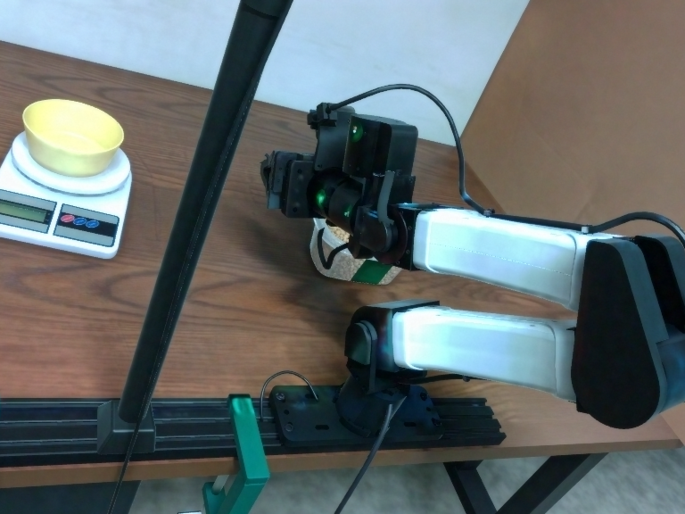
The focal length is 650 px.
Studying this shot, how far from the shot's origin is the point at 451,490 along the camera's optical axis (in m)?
1.712

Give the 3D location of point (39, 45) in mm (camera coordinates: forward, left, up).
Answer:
(1104, 511, 358)

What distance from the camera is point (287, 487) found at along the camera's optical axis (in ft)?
4.996

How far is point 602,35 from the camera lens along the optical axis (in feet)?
3.782

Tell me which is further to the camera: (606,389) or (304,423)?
(304,423)

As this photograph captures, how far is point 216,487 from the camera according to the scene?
0.697 meters

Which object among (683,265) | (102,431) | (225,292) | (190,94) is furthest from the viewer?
(190,94)

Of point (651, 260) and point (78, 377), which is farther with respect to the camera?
point (78, 377)

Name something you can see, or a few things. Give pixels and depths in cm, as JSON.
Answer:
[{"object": "pale yellow bowl", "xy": [70, 126], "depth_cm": 87.6}, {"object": "white kitchen scale", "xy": [41, 195], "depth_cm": 79.5}]

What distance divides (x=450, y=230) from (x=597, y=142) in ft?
2.320

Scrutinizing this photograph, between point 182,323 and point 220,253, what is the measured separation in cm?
15.1

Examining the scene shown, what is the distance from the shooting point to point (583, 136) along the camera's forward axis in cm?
117.6

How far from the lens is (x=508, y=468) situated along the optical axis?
73.07 inches

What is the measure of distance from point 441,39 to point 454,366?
0.931m

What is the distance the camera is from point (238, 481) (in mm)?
623

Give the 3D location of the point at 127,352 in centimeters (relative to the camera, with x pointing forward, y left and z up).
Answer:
(69.5, 22.8, -10.2)

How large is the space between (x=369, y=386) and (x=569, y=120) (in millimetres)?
791

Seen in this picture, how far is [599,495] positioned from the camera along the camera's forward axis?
6.300 feet
